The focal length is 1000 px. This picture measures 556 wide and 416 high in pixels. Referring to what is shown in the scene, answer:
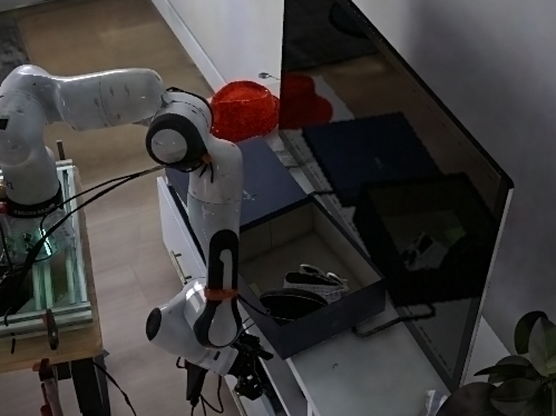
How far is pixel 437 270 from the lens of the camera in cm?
198.3

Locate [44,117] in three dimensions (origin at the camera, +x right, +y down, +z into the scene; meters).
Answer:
(-0.462, -0.179, 1.978)

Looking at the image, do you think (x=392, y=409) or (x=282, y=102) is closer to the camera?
(x=392, y=409)

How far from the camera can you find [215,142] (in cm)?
195.6

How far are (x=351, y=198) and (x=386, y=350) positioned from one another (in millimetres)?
365

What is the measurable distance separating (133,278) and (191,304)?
1.143m

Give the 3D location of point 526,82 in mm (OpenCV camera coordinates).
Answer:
(487, -246, 1955)

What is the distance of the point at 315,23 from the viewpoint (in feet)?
7.437

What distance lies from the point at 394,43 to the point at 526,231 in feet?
1.966

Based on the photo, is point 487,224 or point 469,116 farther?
point 469,116

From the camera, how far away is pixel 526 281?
2164mm

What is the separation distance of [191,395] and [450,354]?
0.577m

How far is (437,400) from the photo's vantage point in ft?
6.608

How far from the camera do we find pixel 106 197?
3.458m

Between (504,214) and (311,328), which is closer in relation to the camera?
(504,214)

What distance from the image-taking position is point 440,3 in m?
2.172

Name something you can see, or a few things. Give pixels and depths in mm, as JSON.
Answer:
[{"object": "white sunglasses", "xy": [313, 269], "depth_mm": 2276}, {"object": "black television", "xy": [418, 235], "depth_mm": 2026}, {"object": "potted plant", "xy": [533, 405], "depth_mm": 1551}]

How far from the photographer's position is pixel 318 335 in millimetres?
2169
